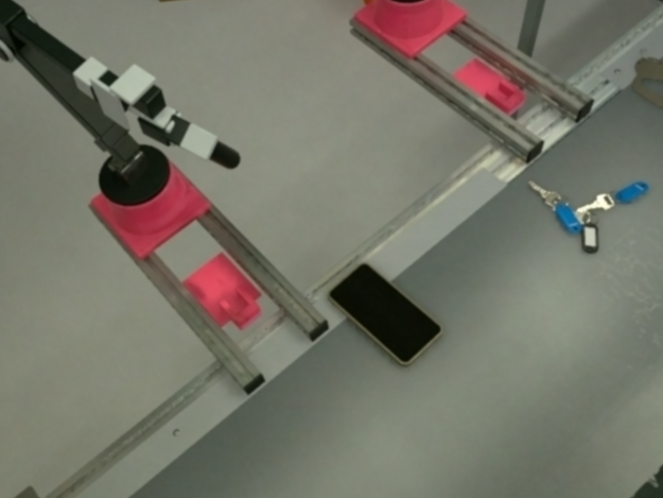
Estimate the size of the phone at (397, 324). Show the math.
True span ≈ 15.1 cm
Opposite edges: (344, 277), (426, 350)
Span in the image = √((426 - 344)² + (350 - 277)²) = 110 px
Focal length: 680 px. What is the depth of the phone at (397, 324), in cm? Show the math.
Distance = focal length × true span / span in the image = 680 × 15.1 / 110 = 93.3 cm
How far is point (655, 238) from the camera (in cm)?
92.8
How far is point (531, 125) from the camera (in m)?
1.035
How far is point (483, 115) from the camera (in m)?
1.020
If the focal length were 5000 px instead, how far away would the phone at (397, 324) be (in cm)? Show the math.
Distance = focal length × true span / span in the image = 5000 × 15.1 / 110 = 686.4 cm
